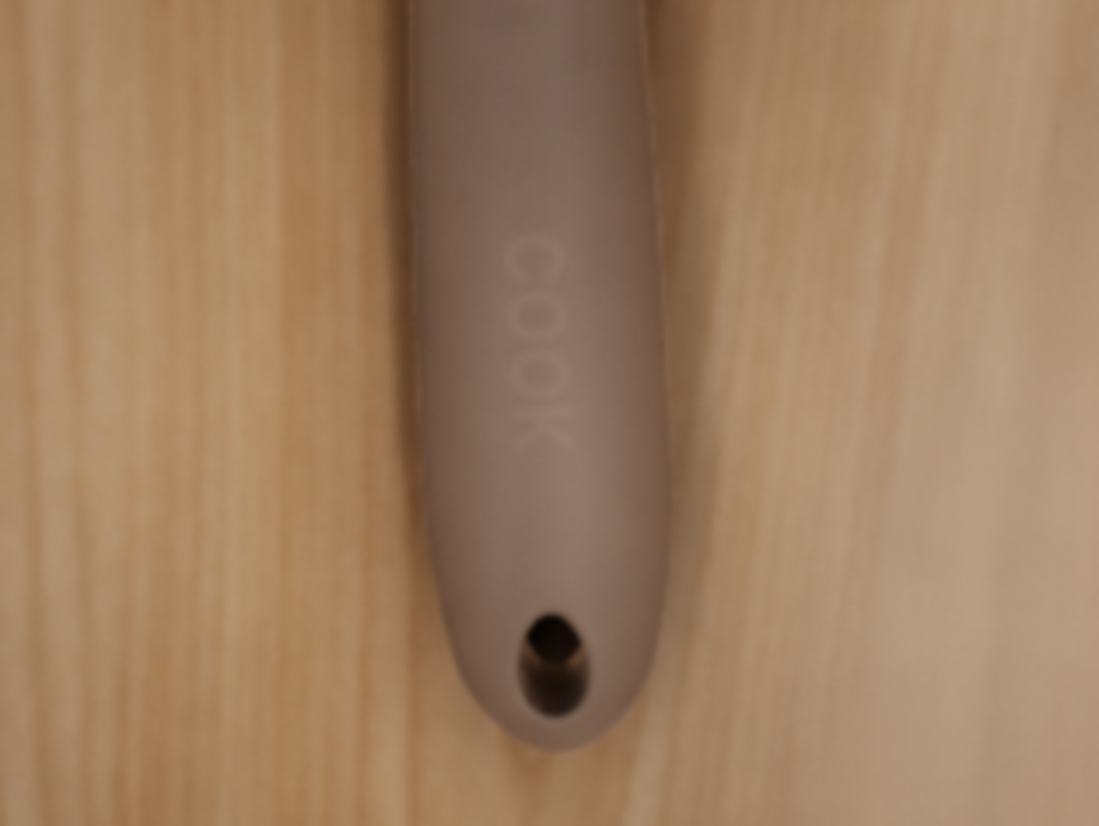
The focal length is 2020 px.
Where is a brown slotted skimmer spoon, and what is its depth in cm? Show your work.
Position in the image: (568, 246)
Edge pixels: (413, 161), (653, 153)
Span in pixels = sqrt((653 - 413)^2 + (161 - 153)^2) = 240 px
True span ≈ 2.2 cm
Distance = focal length * true span / span in pixels = 2020 * 2.2 / 240 = 18.5 cm
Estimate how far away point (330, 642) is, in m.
0.213
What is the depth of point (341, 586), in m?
0.211
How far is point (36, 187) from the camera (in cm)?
20.1
